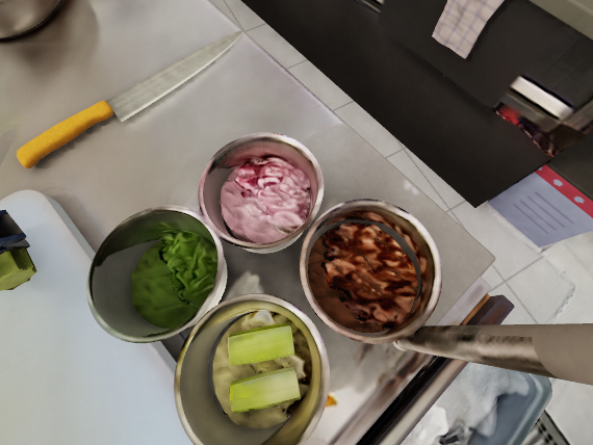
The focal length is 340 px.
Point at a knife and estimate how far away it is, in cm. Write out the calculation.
Pixel: (124, 102)
Edge pixels: (18, 160), (225, 50)
Span in the image = √((225 − 18)² + (160 − 50)²) = 234 px
Real span ≈ 31.8 cm
Distance from the camera = focal length × real span / span in the image = 340 × 31.8 / 234 = 46.2 cm
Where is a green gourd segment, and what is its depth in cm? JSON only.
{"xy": [15, 272], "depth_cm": 34.0}
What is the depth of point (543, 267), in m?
1.24
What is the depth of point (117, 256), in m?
0.36
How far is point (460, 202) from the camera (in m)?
1.34
